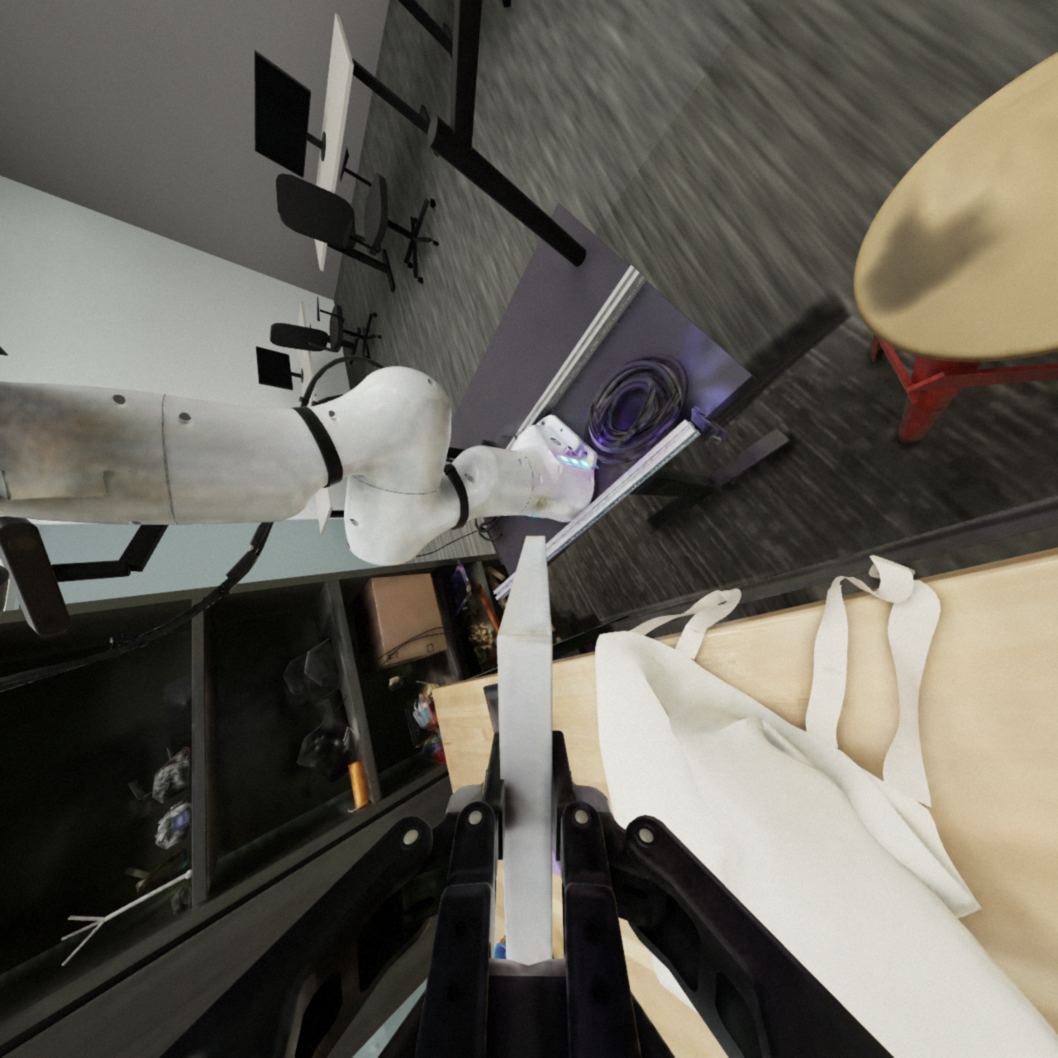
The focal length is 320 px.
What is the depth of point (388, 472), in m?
0.35
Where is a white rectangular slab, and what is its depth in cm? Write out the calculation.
Location: (521, 867)
Endpoints: (500, 750), (551, 750)
Span in the image = 551 - 500 = 51 px
Physical span ≈ 1.9 cm
Depth = focal length * physical span / span in the image = 320 * 1.9 / 51 = 11.9 cm
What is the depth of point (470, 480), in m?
0.46
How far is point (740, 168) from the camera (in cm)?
117.0
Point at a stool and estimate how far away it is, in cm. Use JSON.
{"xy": [932, 288], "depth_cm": 44.3}
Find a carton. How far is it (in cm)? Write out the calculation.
Location: (382, 599)
Endpoints: (386, 577), (406, 662)
Span in the image = sqrt((406 - 386)^2 + (662 - 577)^2) = 87 px
Physical span ≈ 34.6 cm
Depth = focal length * physical span / span in the image = 320 * 34.6 / 87 = 127.3 cm
